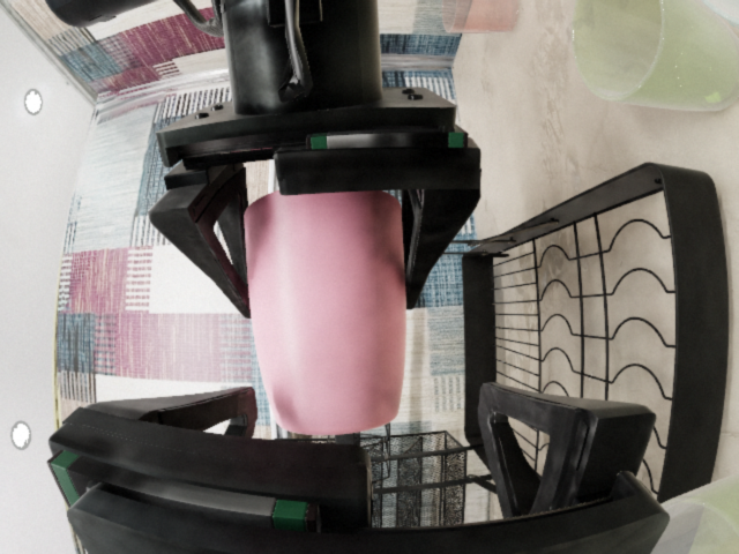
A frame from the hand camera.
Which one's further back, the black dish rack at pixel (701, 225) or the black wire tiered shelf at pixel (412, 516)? The black wire tiered shelf
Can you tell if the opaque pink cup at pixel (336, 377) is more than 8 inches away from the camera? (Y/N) N
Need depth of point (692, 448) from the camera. Approximately 5.1 inches
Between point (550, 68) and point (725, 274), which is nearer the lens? Point (725, 274)
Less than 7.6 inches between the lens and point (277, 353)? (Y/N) Y
